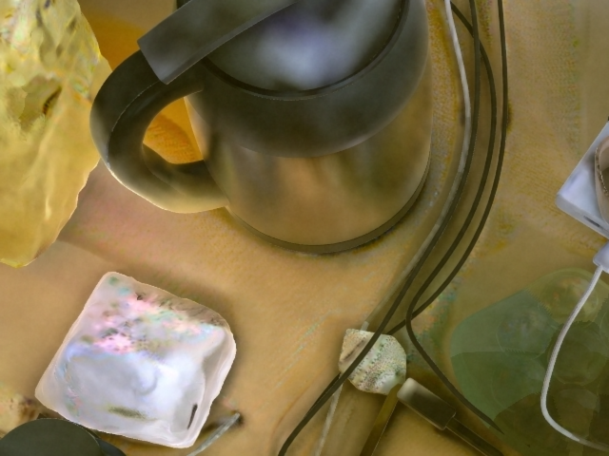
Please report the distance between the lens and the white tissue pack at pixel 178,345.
1090mm from the camera.
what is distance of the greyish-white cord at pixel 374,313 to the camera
Close to 1133mm.
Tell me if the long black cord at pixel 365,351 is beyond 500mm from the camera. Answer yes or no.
yes
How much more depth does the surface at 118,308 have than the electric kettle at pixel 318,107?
By about 154mm.
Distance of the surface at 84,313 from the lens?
1103mm from the camera.
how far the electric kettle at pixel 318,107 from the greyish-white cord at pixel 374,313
Estimated: 223mm.
